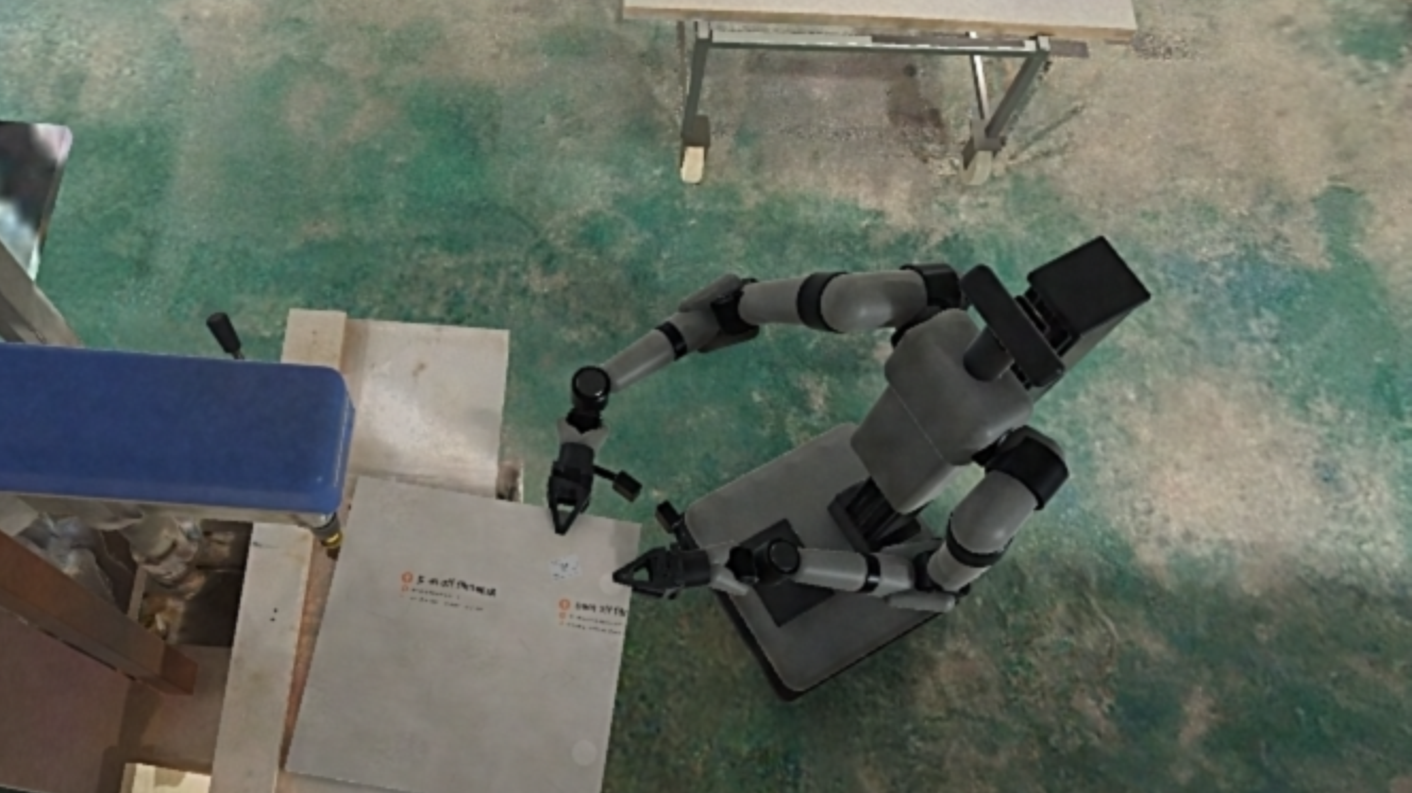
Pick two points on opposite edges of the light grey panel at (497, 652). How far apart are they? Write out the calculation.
Physical span ≈ 44.1 cm
Edges: (321, 622), (618, 673)
Span in the image = √((618 - 321)² + (673 - 622)²) = 301 px
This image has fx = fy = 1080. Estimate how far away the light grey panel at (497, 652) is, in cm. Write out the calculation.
Distance from the camera = focal length × physical span / span in the image = 1080 × 44.1 / 301 = 158.2 cm
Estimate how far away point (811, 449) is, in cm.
245.7
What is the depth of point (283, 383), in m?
1.201
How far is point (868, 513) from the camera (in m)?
2.226
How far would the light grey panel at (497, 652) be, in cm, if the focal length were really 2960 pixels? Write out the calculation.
Distance from the camera = focal length × physical span / span in the image = 2960 × 44.1 / 301 = 433.7 cm
